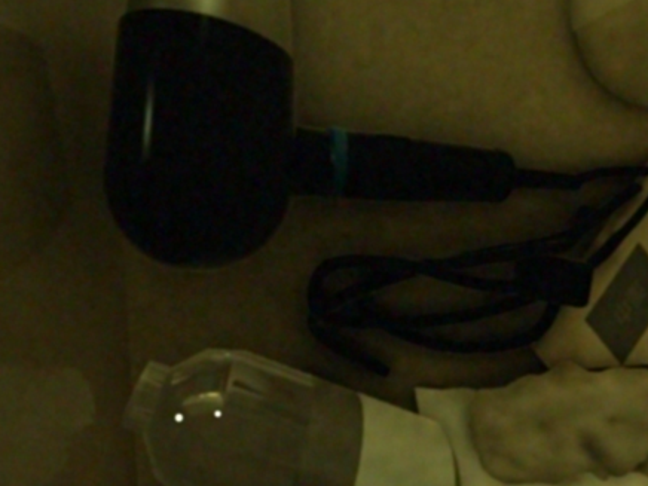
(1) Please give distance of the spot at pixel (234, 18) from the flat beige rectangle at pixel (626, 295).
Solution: 0.24 m
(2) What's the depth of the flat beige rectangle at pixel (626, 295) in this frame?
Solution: 0.25 m
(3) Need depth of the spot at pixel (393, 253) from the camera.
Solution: 0.24 m
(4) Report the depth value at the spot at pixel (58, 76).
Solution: 0.16 m
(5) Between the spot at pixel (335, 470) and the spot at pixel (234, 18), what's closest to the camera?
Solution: the spot at pixel (234, 18)
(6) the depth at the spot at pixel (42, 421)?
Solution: 0.15 m
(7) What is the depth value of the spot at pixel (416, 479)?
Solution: 0.19 m
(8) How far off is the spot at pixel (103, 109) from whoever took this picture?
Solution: 0.20 m
